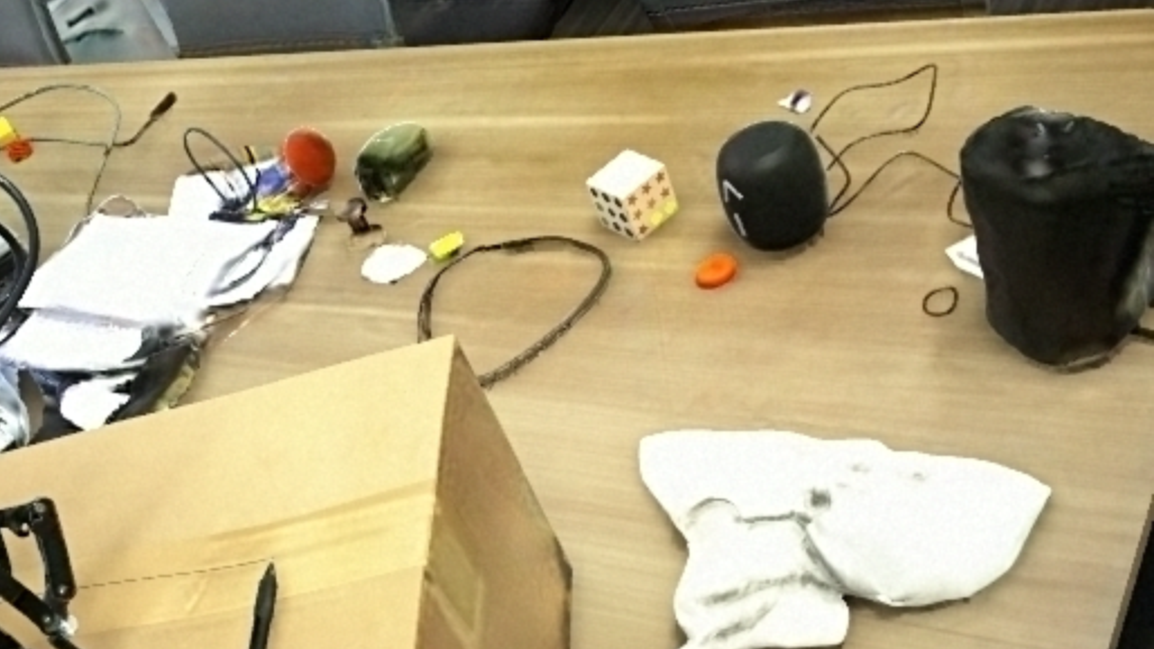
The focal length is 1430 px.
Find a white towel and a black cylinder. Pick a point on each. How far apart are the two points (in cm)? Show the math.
White towel: pixel (878, 526), depth ≈ 99.5 cm
Black cylinder: pixel (1065, 171), depth ≈ 104.9 cm
Gap across the image ≈ 30.0 cm
Depth gap = 104.9 - 99.5 = 5.4 cm
Total distance = sqrt(gap across the image^2 + depth gap^2) = sqrt(30.0^2 + 5.4^2) = 30.5 cm
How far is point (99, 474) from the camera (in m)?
1.025
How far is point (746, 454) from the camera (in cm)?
112.5
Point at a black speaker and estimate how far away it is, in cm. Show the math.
Position in the image: (768, 192)
Edges: (756, 121), (788, 248)
Span in pixels = sqrt((788 - 756)^2 + (248 - 121)^2) = 131 px
True span ≈ 11.9 cm
Depth = focal length * true span / span in pixels = 1430 * 11.9 / 131 = 129.9 cm
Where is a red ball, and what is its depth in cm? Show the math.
Position in the image: (315, 147)
Edges: (310, 128), (310, 183)
Span in pixels = 183 - 128 = 55 px
True span ≈ 6.4 cm
Depth = focal length * true span / span in pixels = 1430 * 6.4 / 55 = 166.4 cm
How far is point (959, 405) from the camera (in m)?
1.114
